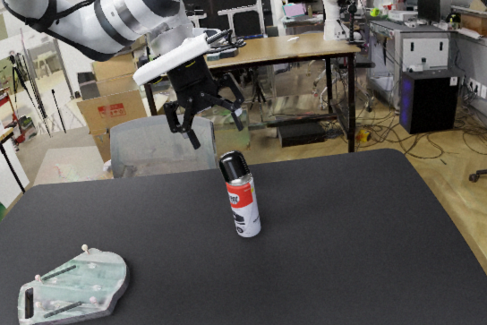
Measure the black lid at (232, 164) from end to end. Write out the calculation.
Actual size ≈ 5.1 cm
Edge pixels: (227, 152), (238, 178)
Apparent size = √((238 - 227)² + (178 - 152)²) = 28 px
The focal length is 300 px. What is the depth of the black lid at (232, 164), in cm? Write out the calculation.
Depth = focal length · actual size / apparent size = 300 · 5.1 / 28 = 54.6 cm
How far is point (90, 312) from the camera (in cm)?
44.6
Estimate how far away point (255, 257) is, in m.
0.568
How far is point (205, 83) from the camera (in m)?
0.526
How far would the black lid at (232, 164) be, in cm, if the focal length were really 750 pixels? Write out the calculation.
Depth = focal length · actual size / apparent size = 750 · 5.1 / 28 = 136.6 cm
